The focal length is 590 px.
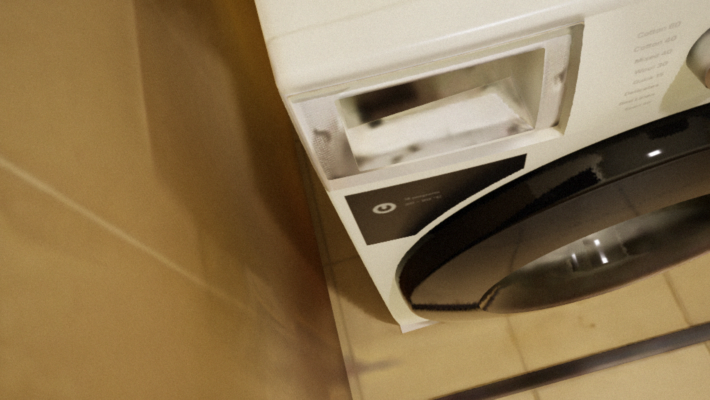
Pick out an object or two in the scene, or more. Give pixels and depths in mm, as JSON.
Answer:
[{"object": "dark machine door", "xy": [471, 274], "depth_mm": 603}]

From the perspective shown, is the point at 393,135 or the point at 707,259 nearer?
the point at 393,135

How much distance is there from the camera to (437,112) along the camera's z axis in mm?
480

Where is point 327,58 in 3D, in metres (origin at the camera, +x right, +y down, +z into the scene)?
(-0.017, -0.087, 0.363)

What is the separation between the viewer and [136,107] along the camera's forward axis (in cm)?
48.9

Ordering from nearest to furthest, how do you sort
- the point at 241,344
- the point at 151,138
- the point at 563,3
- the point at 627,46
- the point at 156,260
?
1. the point at 563,3
2. the point at 627,46
3. the point at 156,260
4. the point at 151,138
5. the point at 241,344

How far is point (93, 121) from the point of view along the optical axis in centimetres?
40.7

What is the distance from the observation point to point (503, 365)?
1062 millimetres

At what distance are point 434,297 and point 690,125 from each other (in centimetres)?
31.9

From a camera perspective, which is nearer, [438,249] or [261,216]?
[438,249]

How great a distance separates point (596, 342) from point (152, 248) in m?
0.87

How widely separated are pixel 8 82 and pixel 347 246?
908mm

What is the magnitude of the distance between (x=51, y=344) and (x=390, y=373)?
863 millimetres

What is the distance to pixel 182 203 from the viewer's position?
52.5 cm

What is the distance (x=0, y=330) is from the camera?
0.26 m

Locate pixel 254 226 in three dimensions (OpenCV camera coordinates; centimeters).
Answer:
(-12.9, 3.3, 75.4)

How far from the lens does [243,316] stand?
0.60 m

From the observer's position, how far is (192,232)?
530mm
